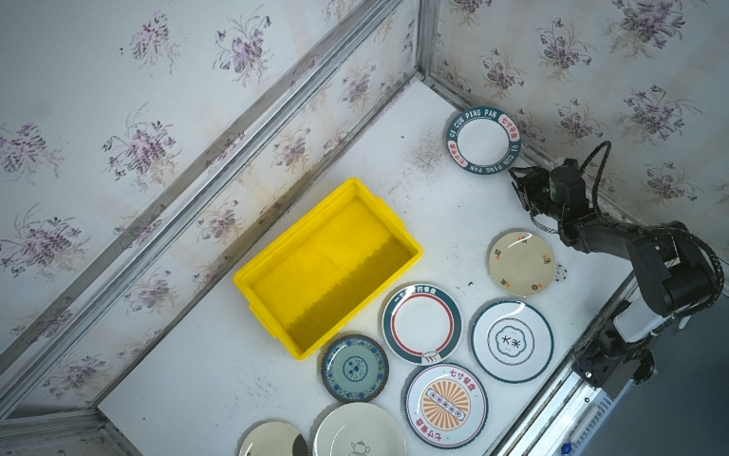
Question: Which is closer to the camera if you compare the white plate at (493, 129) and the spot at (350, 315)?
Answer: The spot at (350, 315)

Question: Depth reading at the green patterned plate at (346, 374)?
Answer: About 124 cm

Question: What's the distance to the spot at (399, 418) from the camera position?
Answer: About 122 cm

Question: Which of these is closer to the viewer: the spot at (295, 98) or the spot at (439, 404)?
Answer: The spot at (295, 98)

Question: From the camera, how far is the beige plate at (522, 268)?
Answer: About 128 cm

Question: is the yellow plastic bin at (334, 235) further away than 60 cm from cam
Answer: Yes

